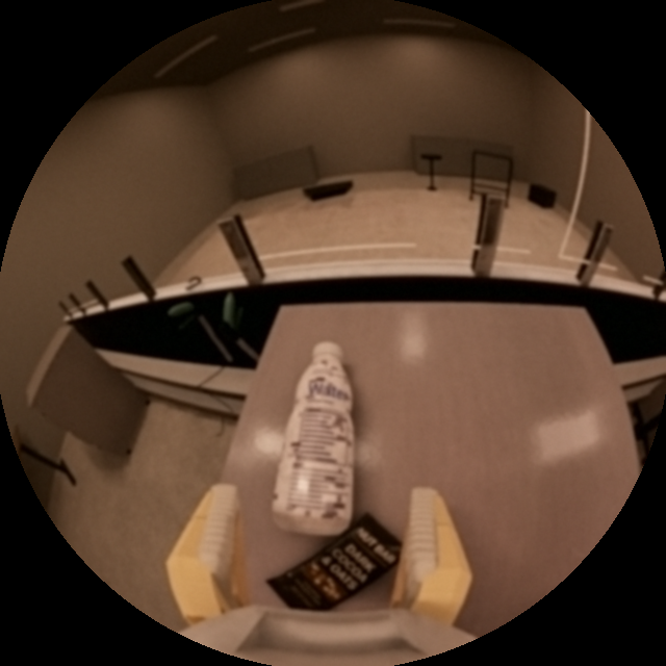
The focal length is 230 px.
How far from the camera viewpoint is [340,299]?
61.7 cm

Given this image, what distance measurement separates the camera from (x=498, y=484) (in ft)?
0.516

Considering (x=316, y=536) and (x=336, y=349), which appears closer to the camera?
(x=316, y=536)

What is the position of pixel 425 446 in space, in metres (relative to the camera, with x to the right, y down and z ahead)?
(0.094, 0.117, 0.206)

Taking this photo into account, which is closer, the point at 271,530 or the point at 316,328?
the point at 271,530

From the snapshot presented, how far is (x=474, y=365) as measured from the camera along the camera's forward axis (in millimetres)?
251

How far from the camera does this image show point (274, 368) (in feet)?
1.010

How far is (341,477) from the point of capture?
15.9 cm

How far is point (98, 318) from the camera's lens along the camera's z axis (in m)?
1.014

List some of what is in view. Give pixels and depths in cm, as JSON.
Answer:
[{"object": "white plastic bottle", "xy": [329, 467], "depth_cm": 15.9}, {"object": "black snack bar", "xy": [359, 564], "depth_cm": 13.2}]

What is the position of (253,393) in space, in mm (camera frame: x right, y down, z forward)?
(-105, 80, 287)

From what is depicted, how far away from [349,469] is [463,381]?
16.8cm

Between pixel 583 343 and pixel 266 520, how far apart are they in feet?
1.637

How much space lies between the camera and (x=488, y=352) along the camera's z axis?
25.7cm

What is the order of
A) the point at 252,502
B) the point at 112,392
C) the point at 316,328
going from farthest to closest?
1. the point at 112,392
2. the point at 316,328
3. the point at 252,502

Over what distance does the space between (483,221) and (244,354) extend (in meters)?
0.951

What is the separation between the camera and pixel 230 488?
0.106 metres

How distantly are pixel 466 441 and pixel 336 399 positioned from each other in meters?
0.147
